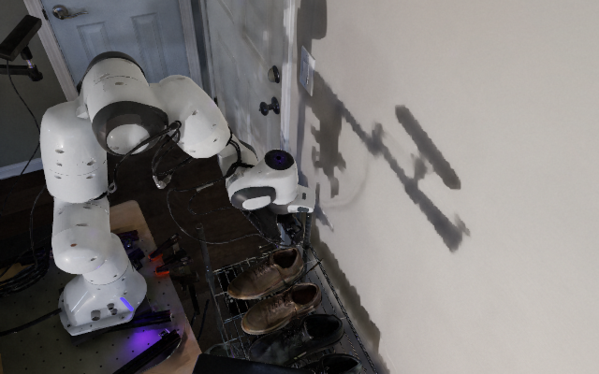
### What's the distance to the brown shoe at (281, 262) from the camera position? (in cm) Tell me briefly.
Close to 161 cm.

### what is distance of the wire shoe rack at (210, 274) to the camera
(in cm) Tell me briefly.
About 158 cm from the camera.

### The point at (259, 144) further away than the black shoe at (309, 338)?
Yes.

